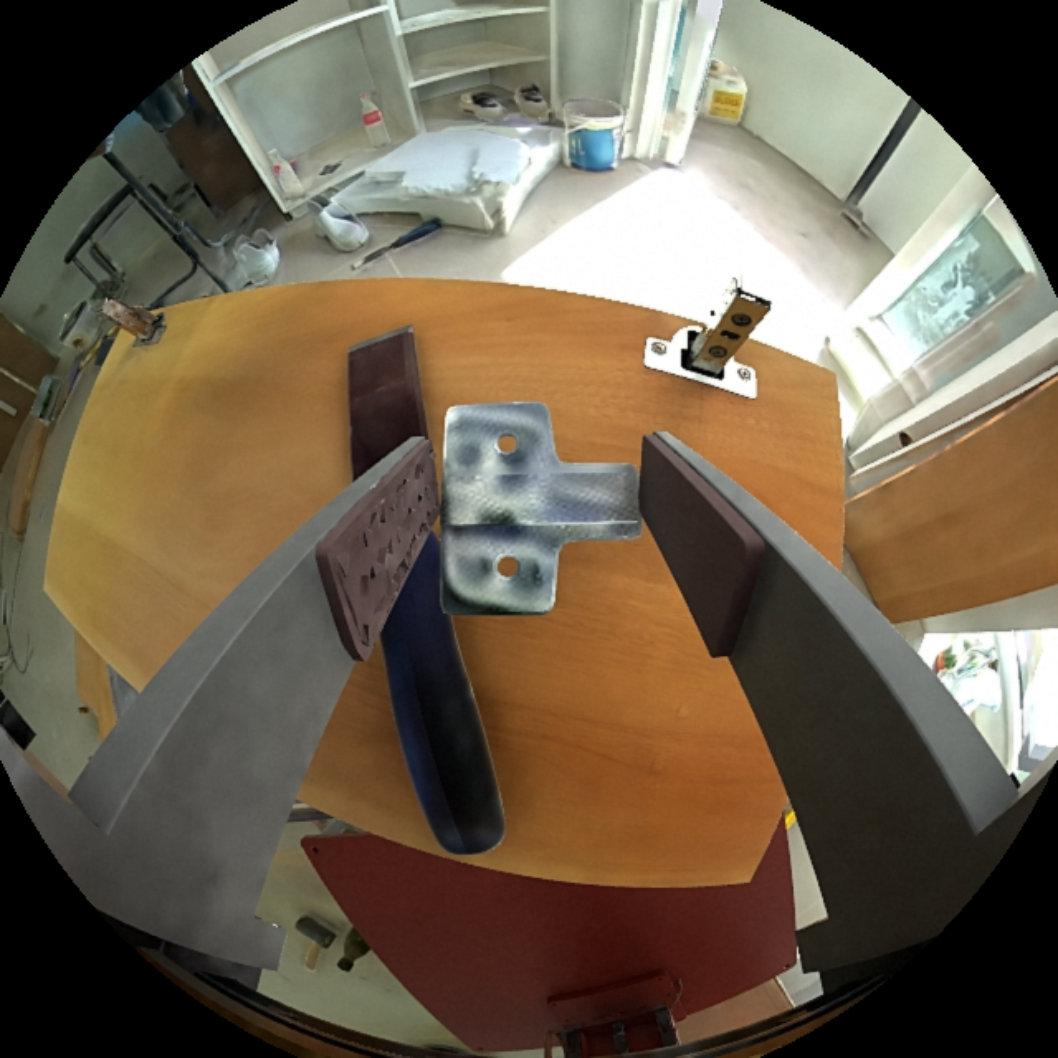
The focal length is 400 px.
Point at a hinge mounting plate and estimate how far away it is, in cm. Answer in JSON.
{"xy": [483, 516], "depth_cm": 9.5}
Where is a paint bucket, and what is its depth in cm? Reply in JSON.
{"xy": [586, 146], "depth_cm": 74.4}
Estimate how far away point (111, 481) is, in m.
0.187
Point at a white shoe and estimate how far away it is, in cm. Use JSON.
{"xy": [347, 232], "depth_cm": 74.1}
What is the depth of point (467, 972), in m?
0.281
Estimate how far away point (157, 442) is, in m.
0.189
